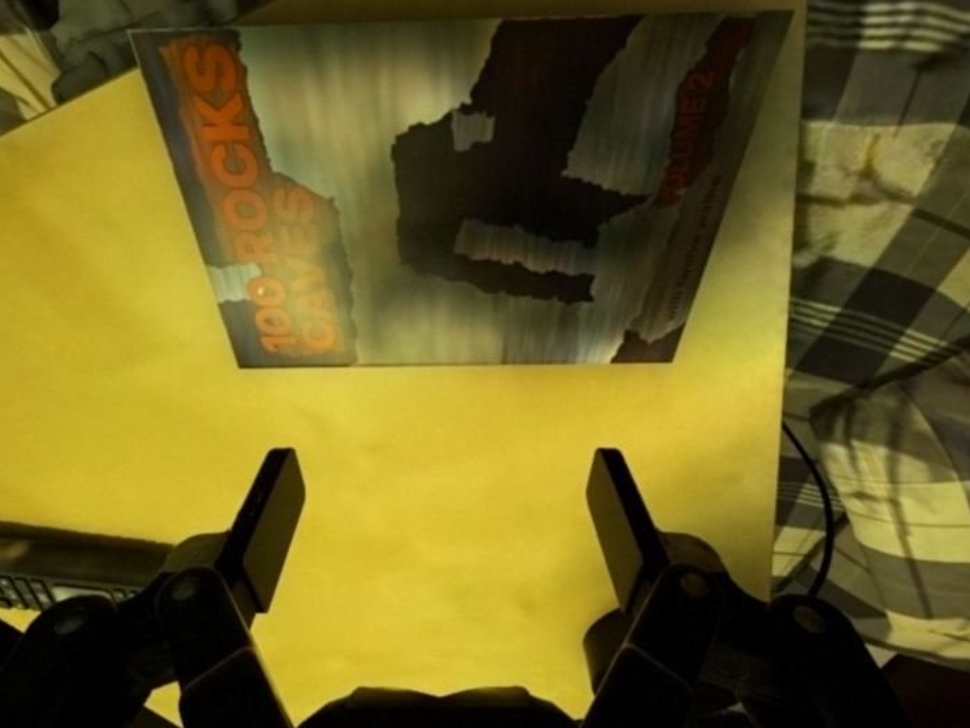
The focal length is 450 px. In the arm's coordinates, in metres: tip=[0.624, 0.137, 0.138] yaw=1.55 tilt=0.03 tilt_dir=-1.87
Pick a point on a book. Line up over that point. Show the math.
Book: pixel (474, 256)
Where the gripper would land: (452, 335)
Offset right in the picture ≈ 0.008 m
Offset up in the picture ≈ 0.046 m
Picture right, in the arm's axes = (cos(yaw), sin(yaw)) = (cos(1.55), sin(1.55)) = (0.021, 1.000)
Picture up, in the arm's axes = (-sin(yaw), cos(yaw)) = (-1.000, 0.021)
Move = offset right × picture right + offset up × picture up = 0.008 × (0.021, 1.000) + 0.046 × (-1.000, 0.021) = (-0.046, 0.009) m
Target = tip + move = (0.624, 0.137) + (-0.046, 0.009) = (0.578, 0.146) m
Distance to move = √((-0.046)² + 0.009²) = 0.047 m
Lined up to begin with (within 0.02 m)? 0.047 ≥ 0.02, so no
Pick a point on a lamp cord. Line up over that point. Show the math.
Lamp cord: pixel (824, 564)
Where the gripper would land: (452, 335)
Offset right in the picture ≈ 0.247 m
Offset up in the picture ≈ -0.173 m
Picture right, in the arm's axes = (cos(yaw), sin(yaw)) = (cos(1.55), sin(1.55)) = (0.021, 1.000)
Picture up, in the arm's axes = (-sin(yaw), cos(yaw)) = (-1.000, 0.021)
Move = offset right × picture right + offset up × picture up = 0.247 × (0.021, 1.000) + (-0.173) × (-1.000, 0.021) = (0.178, 0.243) m
Target = tip + move = (0.624, 0.137) + (0.178, 0.243) = (0.802, 0.380) m
Distance to move = √(0.178² + 0.243²) = 0.301 m
Lined up to begin with (within 0.02 m)? 0.301 ≥ 0.02, so no
